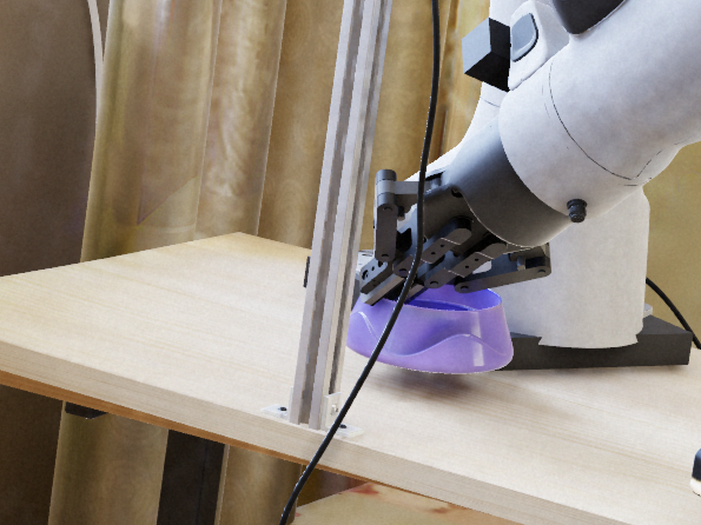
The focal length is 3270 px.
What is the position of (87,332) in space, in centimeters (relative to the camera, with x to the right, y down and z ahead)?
(-16.0, 4.3, 199.4)

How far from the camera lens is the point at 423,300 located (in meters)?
2.02

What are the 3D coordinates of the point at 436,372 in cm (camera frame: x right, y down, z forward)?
(5.1, 6.5, 193.5)

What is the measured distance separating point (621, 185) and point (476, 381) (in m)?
0.24

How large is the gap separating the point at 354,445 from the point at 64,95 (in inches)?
32.91

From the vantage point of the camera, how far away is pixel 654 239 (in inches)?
101.37

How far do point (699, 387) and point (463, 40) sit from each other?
1.050ft

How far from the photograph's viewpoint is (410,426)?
1882 mm

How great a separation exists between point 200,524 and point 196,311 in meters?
0.16

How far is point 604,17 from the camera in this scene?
1766 millimetres

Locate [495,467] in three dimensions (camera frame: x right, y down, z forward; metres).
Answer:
(0.081, 0.114, 1.821)

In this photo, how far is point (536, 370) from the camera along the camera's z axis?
2.06 meters

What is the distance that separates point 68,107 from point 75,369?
71.8cm

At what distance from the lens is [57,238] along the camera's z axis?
2.64 meters

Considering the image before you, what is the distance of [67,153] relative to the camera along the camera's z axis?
8.627 feet

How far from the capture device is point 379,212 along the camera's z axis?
6.136 feet

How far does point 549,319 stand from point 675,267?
21.23 inches

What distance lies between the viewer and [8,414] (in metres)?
2.62
